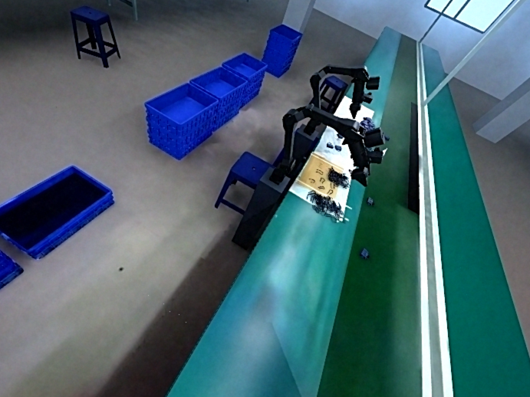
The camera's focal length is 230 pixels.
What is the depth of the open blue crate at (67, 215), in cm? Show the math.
Physical size ~ 40.9 cm
Edge pixels: (32, 187), (70, 236)
Apparent size = sqrt((70 - 32)**2 + (236 - 187)**2) = 62 px
Depth = focal length * physical size / apparent size = 230 * 40.9 / 62 = 151.7 cm
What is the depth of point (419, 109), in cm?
255.2
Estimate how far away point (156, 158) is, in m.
2.109
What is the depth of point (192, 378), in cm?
67.4
